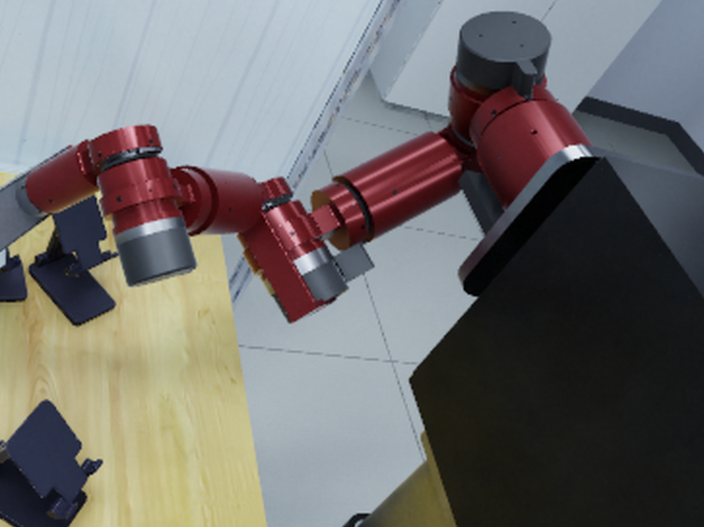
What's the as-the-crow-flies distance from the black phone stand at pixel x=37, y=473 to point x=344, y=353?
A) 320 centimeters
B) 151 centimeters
B) 151 centimeters
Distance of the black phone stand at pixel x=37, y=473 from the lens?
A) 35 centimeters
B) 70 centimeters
B) 70 centimeters
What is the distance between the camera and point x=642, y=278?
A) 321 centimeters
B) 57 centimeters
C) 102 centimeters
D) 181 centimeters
B) 57 centimeters
